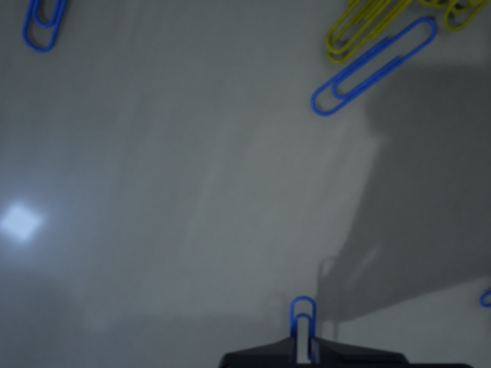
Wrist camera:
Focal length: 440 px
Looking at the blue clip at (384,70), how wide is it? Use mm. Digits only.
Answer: 11
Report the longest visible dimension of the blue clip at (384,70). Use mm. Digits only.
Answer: 50
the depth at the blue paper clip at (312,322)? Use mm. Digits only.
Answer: 189
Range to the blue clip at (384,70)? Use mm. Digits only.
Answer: 158
